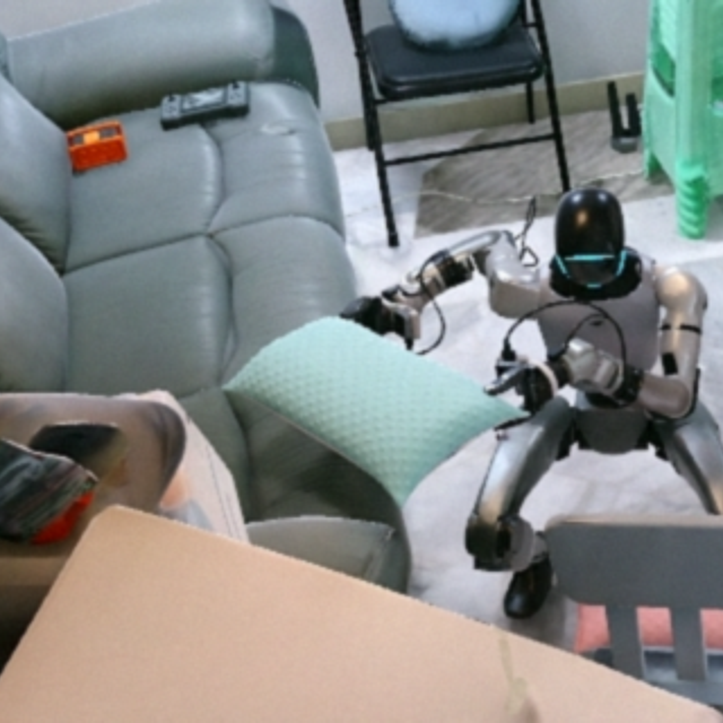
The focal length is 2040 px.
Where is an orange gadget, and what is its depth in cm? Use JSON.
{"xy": [82, 152], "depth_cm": 426.5}
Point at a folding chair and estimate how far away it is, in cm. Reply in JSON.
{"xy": [389, 50], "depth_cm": 472.0}
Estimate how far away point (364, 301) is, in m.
3.387
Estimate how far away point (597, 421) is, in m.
3.606
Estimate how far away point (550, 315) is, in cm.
335.5
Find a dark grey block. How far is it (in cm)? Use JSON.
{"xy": [179, 114], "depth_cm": 438.6}
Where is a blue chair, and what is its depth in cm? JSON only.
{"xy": [645, 575], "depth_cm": 290.3}
